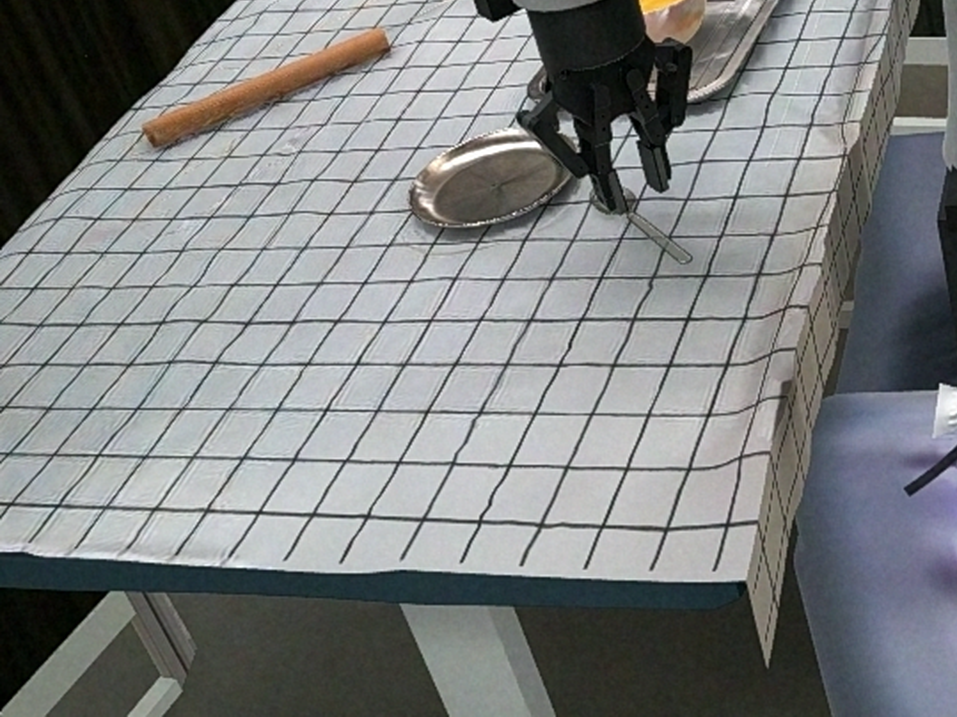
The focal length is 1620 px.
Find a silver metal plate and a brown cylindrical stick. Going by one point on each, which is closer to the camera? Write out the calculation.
Silver metal plate: at (499, 162), depth ≈ 130.0 cm
Brown cylindrical stick: at (235, 98), depth ≈ 147.5 cm
Comparison: 130.0 < 147.5
Answer: silver metal plate
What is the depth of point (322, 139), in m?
1.406
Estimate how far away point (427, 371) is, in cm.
108.2
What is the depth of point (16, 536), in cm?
102.9
